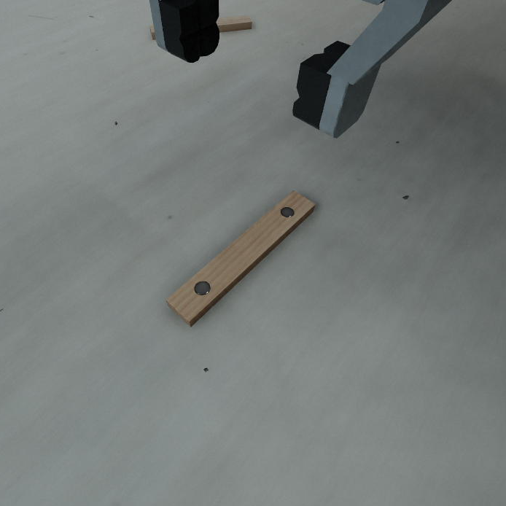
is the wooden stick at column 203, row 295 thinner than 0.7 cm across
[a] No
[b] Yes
a
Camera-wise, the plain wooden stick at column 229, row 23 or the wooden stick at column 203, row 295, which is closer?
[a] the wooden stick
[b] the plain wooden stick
a
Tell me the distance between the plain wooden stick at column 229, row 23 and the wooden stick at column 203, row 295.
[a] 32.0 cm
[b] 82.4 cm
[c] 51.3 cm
a
